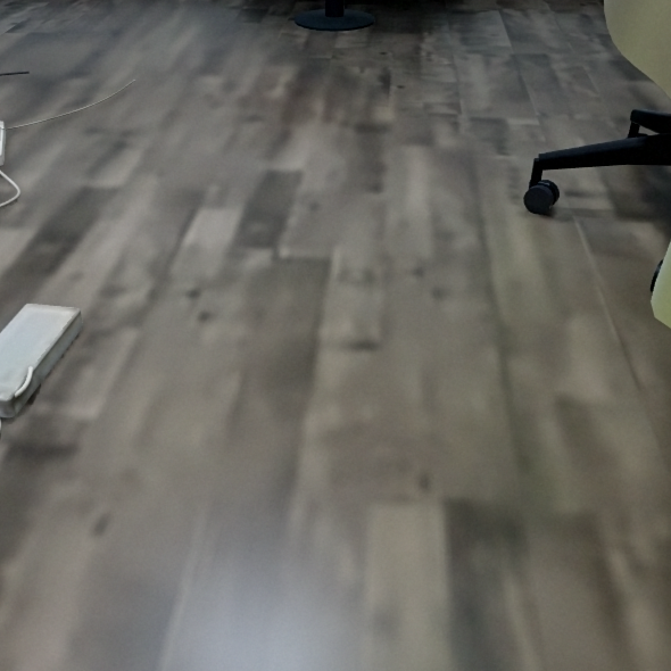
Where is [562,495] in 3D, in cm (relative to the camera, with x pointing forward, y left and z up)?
(106.7, -29.1, -20.5)

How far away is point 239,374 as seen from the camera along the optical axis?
1278mm

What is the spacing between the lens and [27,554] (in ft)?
3.184

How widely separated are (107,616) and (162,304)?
665 mm

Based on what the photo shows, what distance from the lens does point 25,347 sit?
127.1cm

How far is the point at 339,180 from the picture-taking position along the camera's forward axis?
191.0 centimetres

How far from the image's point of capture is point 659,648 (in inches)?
34.49

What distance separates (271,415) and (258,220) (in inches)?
25.64

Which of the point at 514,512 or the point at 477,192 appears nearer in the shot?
the point at 514,512

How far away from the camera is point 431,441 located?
1151mm

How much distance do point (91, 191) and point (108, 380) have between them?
2.408 feet

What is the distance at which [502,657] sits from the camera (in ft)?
2.832

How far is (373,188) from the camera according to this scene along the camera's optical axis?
187.4 cm

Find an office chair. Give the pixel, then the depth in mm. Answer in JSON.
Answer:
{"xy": [654, 146], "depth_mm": 1657}

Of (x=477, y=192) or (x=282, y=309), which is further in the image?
(x=477, y=192)

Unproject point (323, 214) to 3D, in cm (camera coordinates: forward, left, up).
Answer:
(176.1, 2.6, 25.6)

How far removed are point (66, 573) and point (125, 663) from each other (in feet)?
0.494

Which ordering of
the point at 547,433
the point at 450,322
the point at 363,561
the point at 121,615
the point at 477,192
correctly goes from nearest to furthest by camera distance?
the point at 121,615 < the point at 363,561 < the point at 547,433 < the point at 450,322 < the point at 477,192
